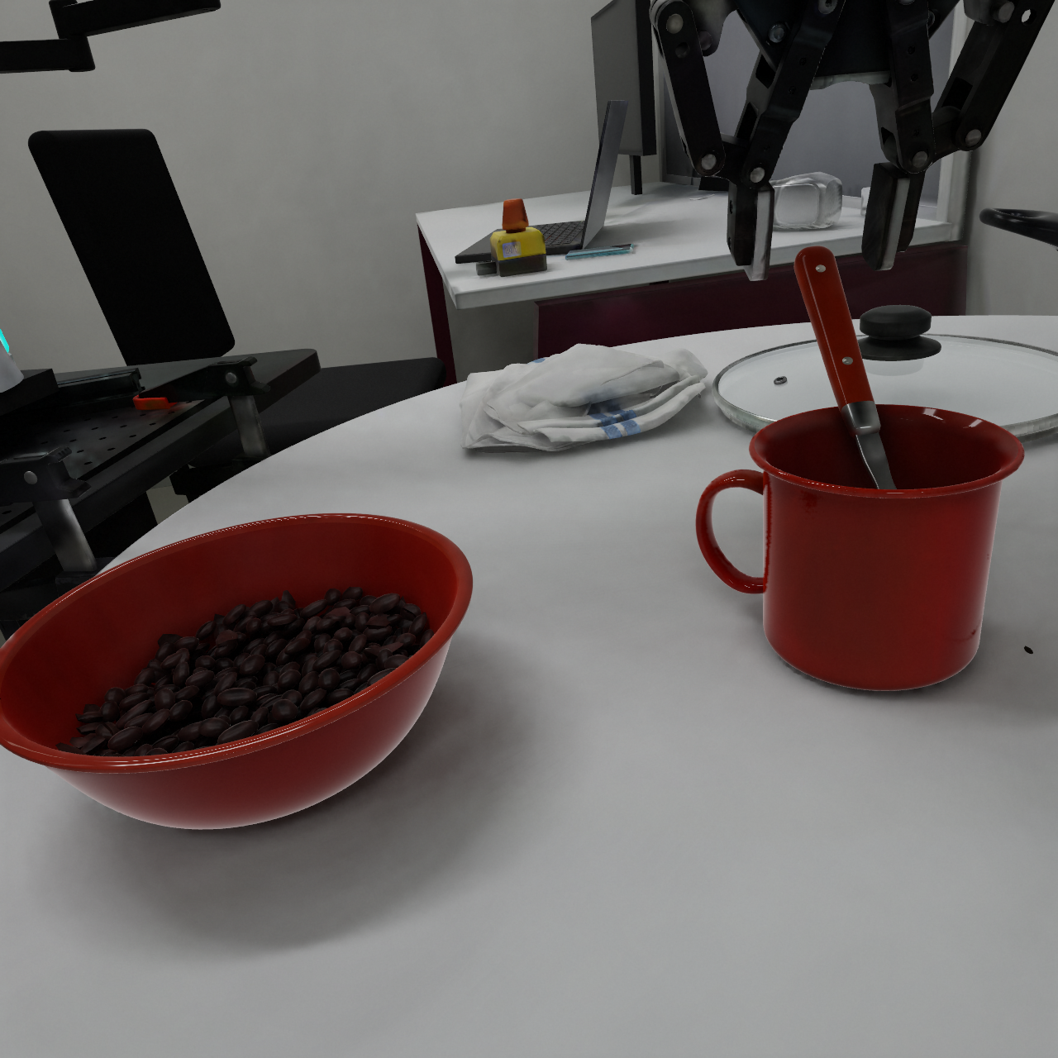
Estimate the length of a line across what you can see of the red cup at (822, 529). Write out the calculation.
True size: about 10.8 cm
Endpoints: (699, 500), (989, 570)
Size in pixels = sqrt((989 - 699)^2 + (570 - 500)^2) = 298 px
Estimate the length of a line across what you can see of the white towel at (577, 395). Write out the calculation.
True size: about 19.2 cm
Endpoints: (462, 421), (704, 367)
Size in pixels = sqrt((704 - 462)^2 + (421 - 367)^2) = 248 px
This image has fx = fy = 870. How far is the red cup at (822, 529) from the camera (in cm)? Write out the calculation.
Distance = focal length * true size / size in pixels = 870 * 10.8 / 298 = 31.5 cm
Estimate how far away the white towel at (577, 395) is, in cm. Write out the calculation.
Distance = focal length * true size / size in pixels = 870 * 19.2 / 248 = 67.4 cm
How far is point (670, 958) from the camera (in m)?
0.225
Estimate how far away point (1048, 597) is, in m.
0.360
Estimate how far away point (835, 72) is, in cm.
30.3
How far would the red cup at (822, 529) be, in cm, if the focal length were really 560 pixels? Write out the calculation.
Distance = focal length * true size / size in pixels = 560 * 10.8 / 298 = 20.3 cm
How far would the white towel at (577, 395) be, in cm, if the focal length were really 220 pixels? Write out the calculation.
Distance = focal length * true size / size in pixels = 220 * 19.2 / 248 = 17.0 cm
